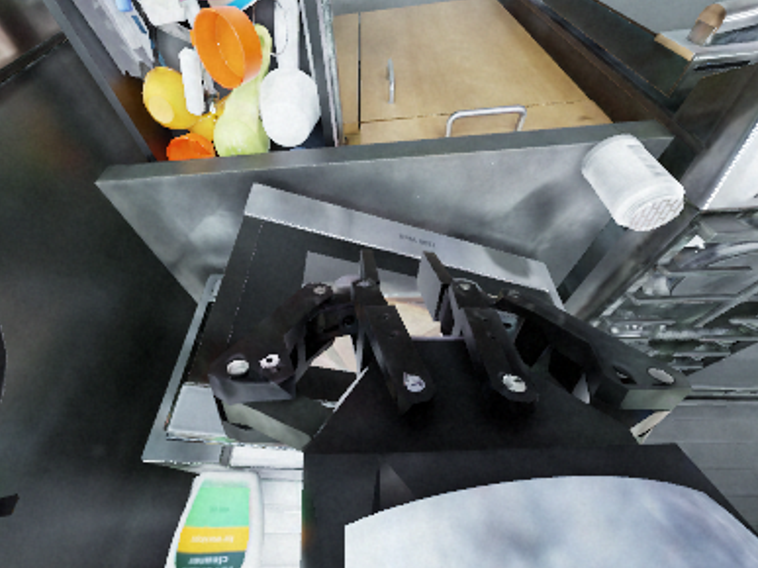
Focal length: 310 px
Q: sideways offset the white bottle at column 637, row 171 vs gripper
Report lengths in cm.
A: 26.0 centimetres to the right
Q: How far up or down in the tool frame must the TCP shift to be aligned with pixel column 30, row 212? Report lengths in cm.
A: 2.1 centimetres down
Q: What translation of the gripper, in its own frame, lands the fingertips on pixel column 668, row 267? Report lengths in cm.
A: 36.3 centimetres to the right; 8.8 centimetres down; 17.9 centimetres forward
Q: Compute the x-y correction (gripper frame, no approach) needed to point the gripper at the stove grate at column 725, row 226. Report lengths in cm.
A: 36.7 centimetres to the right; 2.9 centimetres down
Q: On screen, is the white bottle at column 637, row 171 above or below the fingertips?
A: above
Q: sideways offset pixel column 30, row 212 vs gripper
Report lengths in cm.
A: 36.6 centimetres to the left
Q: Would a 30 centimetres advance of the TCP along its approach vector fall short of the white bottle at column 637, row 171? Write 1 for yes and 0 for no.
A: 0
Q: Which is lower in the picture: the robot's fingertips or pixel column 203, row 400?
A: pixel column 203, row 400
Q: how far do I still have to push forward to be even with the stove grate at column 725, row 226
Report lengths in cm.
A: ~15.5 centimetres
